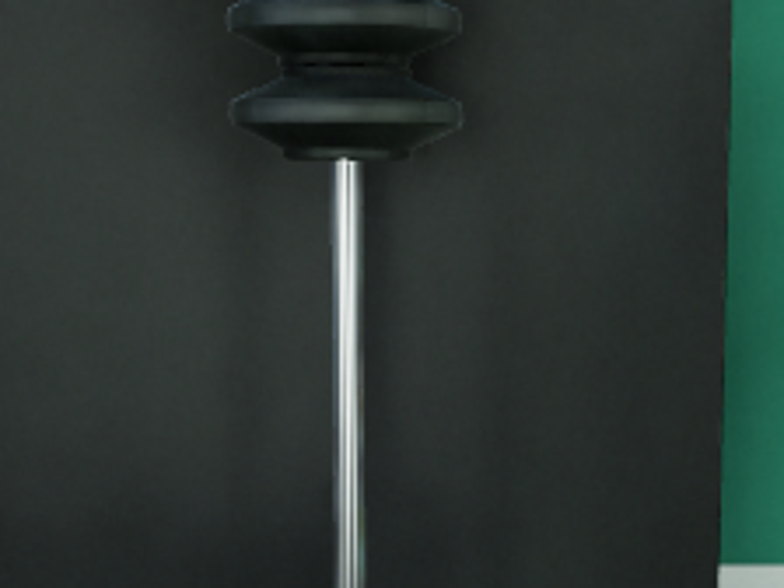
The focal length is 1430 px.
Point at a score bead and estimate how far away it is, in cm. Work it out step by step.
Position in the image: (348, 8)
Opposite edges: (227, 17), (462, 17)
Apparent size = 462 − 227 = 235 px
Real size ≈ 3.0 cm
Depth = focal length × real size / apparent size = 1430 × 3.0 / 235 = 18.3 cm
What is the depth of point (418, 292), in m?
0.217
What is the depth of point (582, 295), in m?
0.217
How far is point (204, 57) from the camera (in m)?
0.213
